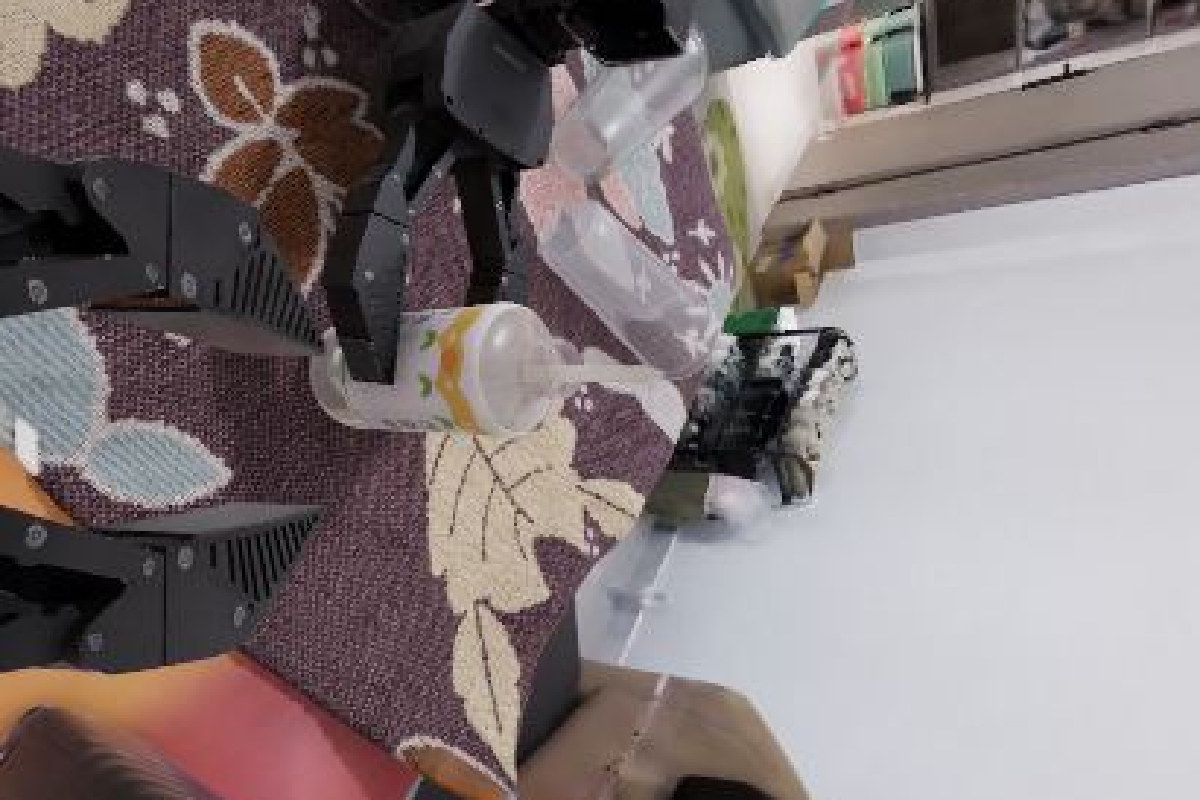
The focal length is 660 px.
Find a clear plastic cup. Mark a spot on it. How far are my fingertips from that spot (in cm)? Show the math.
Where the fingertips would meet: pixel (280, 429), depth ≈ 20.5 cm
Clear plastic cup: pixel (623, 264), depth ≈ 51.8 cm
Forward = object depth − fingertip depth = 51.8 − 20.5 = 31.3 cm
Right of the fingertips ≈ 14.6 cm
Down from the fingertips ≈ -14.8 cm
Straight-line distance = √(forward² + right² + down²) = √(31.3² + 14.6² + (-14.8)²) = 37.6 cm
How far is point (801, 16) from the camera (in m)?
1.633
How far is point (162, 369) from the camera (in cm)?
31.0
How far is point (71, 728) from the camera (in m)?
0.259
